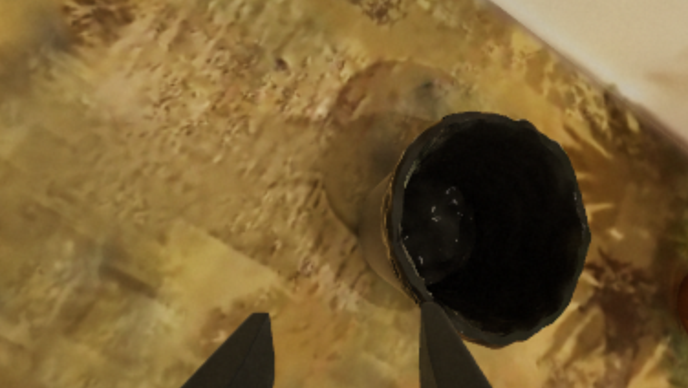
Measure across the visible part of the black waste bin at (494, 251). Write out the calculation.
Real span ≈ 27.7 cm
Opposite edges: (400, 156), (572, 292)
Apparent span = √((572 − 400)² + (292 − 156)²) = 219 px
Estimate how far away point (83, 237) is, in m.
0.772
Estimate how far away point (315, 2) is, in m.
0.949
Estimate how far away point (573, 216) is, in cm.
76.8
